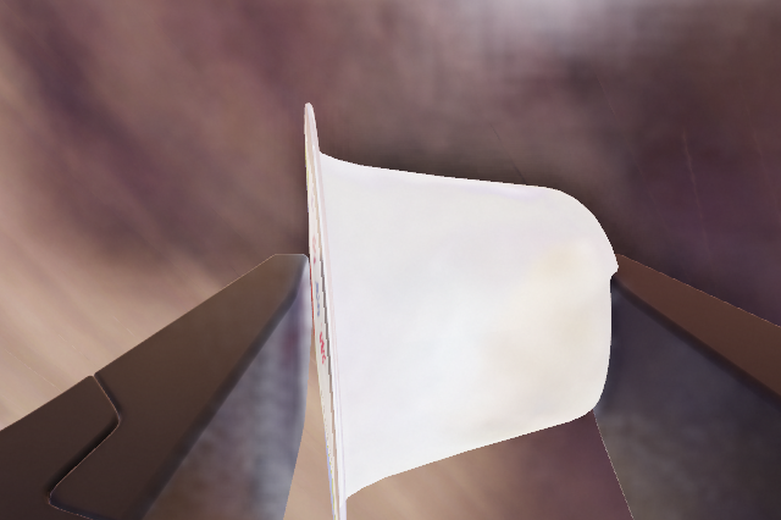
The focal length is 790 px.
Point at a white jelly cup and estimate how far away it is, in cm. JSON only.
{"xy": [455, 338], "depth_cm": 7.6}
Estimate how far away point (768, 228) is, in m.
0.097
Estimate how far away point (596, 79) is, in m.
0.093
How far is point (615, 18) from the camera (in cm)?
8.9
